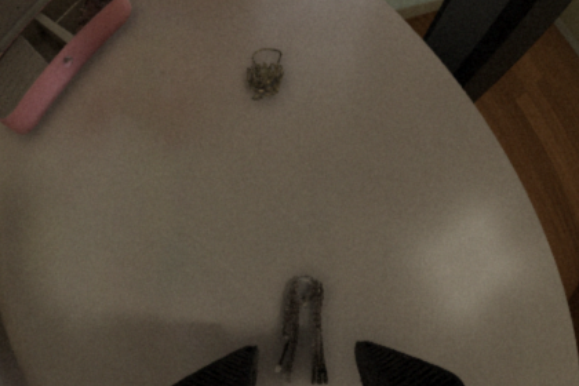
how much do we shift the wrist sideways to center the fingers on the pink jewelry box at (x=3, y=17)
left 29.1 cm
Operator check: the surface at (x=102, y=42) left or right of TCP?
left
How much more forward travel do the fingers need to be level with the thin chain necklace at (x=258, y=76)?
7.2 cm
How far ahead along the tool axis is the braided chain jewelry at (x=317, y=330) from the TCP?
1.5 cm
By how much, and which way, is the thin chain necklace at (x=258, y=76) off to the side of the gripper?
left 2.7 cm
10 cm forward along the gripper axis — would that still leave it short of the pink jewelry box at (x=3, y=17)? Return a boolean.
false
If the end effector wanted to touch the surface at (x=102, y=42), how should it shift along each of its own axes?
left 16.7 cm, up 18.5 cm and forward 8.9 cm
